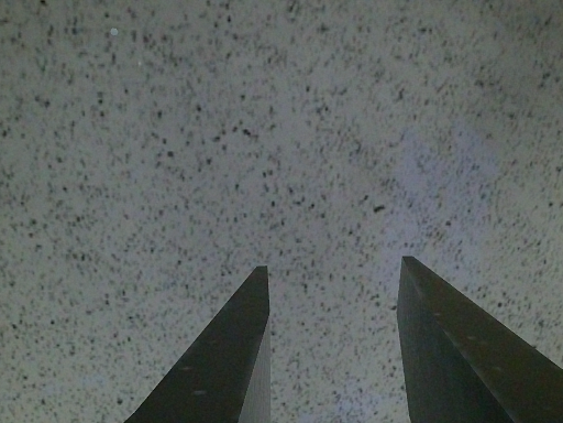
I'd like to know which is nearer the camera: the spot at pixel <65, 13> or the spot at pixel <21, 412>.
the spot at pixel <65, 13>
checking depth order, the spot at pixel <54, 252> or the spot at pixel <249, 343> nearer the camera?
the spot at pixel <249, 343>
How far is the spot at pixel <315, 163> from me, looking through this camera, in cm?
about 24.9 centimeters
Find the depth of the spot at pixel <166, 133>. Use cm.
about 23.9 centimeters
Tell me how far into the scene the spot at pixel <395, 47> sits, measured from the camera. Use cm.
about 23.5 centimeters
